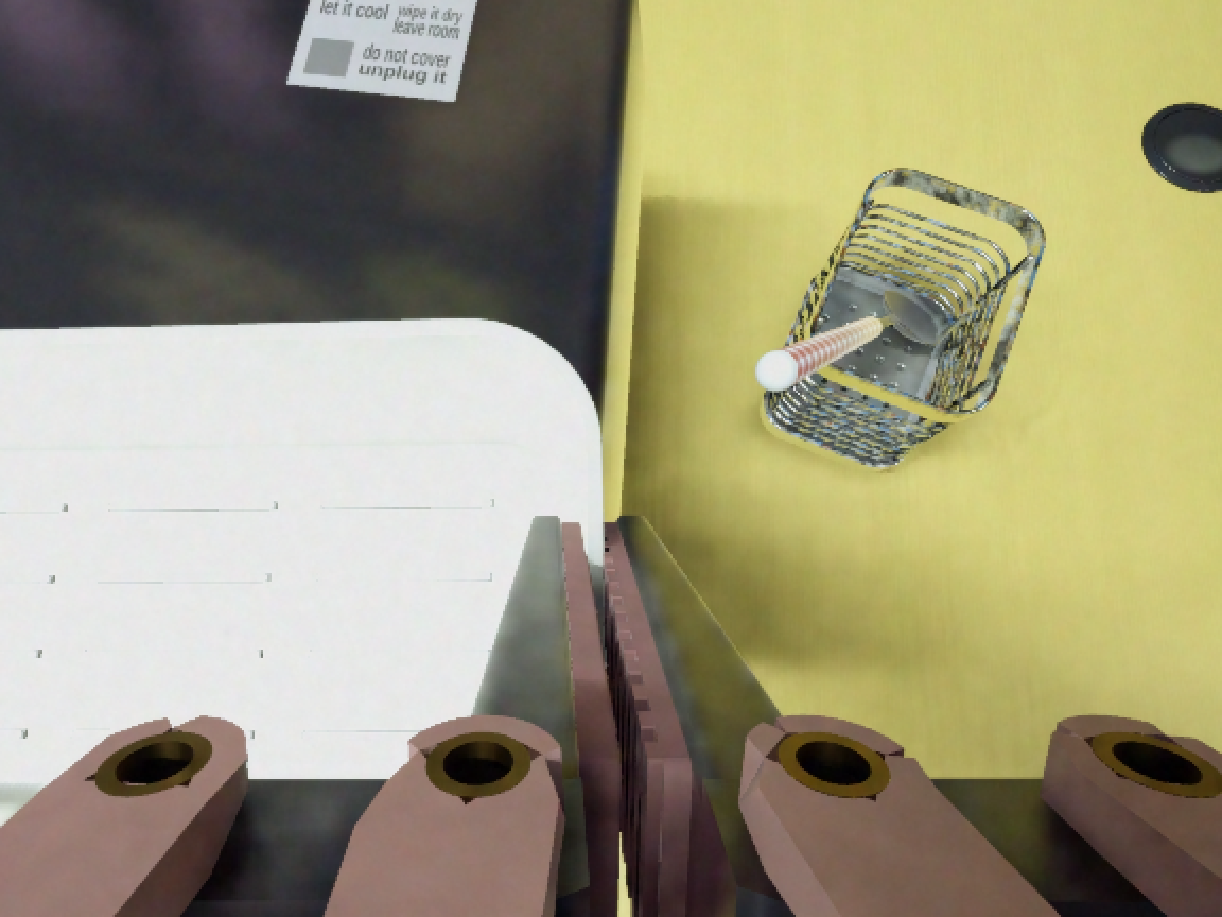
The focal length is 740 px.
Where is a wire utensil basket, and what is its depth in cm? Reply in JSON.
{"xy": [881, 374], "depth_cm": 38.7}
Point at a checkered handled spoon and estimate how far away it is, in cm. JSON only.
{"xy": [909, 315], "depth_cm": 38.5}
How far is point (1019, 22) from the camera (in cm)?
45.3
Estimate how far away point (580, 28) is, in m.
0.221
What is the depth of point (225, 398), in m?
0.123
